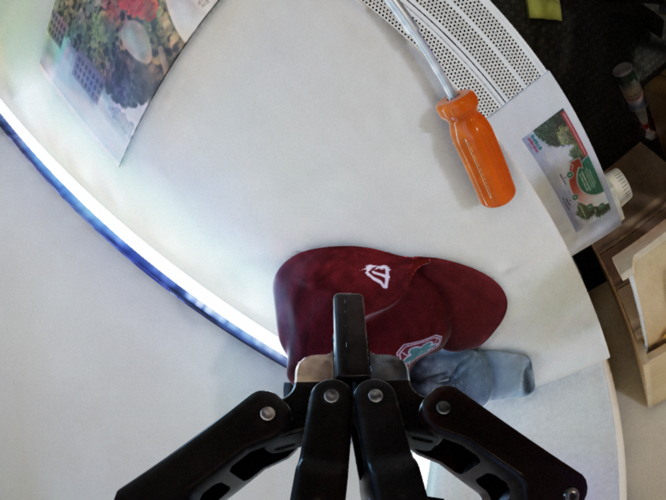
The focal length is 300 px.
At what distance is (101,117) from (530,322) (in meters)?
0.566

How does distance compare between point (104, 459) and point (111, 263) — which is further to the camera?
point (111, 263)

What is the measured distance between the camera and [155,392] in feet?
0.967

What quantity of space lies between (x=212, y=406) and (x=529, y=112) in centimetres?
56.4

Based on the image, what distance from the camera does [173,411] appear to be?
0.298m

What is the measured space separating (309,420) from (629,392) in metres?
1.327

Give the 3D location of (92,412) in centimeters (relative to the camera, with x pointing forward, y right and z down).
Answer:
(22.8, -28.3, 19.1)

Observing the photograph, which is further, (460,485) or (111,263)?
(460,485)

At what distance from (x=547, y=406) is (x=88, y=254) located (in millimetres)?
749

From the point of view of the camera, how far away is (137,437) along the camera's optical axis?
0.250m

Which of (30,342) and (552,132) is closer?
(30,342)

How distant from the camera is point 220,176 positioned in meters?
0.270

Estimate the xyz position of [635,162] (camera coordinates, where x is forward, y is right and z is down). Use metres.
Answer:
(0.578, 0.998, -0.289)

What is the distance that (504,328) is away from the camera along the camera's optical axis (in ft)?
1.042

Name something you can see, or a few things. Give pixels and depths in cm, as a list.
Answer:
- orange screwdriver [481, 141]: 16.3 cm

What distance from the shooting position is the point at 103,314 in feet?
0.965

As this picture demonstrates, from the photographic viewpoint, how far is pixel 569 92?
2.144ft

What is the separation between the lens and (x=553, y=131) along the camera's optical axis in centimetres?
29.3
